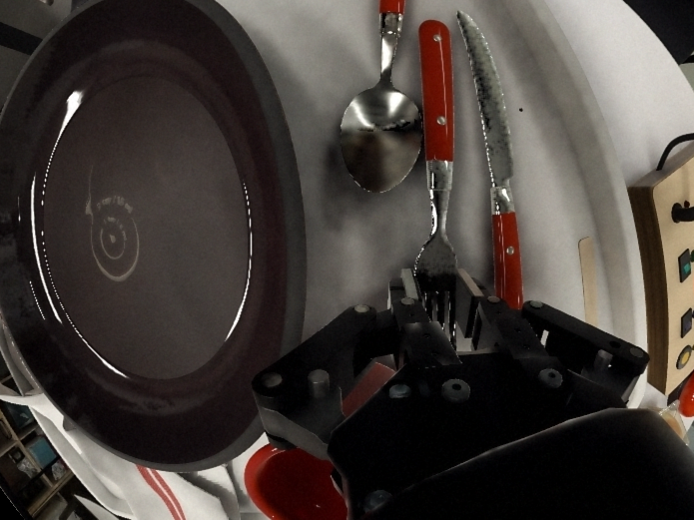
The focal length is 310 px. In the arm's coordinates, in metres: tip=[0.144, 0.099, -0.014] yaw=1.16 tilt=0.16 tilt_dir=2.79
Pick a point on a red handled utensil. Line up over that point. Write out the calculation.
Red handled utensil: at (368, 144)
Going straight down, the gripper lands at: (429, 284)
Gap right in the image ≈ -0.035 m
Gap up in the image ≈ 0.074 m
Image right, in the arm's axes = (cos(yaw), sin(yaw)) = (cos(1.16), sin(1.16)) = (0.399, 0.917)
Image up, in the arm's axes = (-sin(yaw), cos(yaw)) = (-0.917, 0.399)
Move = gap right × image right + gap up × image up = -0.035 × (0.399, 0.917) + 0.074 × (-0.917, 0.399) = (-0.082, -0.003) m
New position = tip + move = (0.144, 0.099) + (-0.082, -0.003) = (0.062, 0.096) m
Distance to move = √((-0.082)² + (-0.003)²) = 0.082 m
Already lined up (within 0.02 m)? 0.082 ≥ 0.02, so no
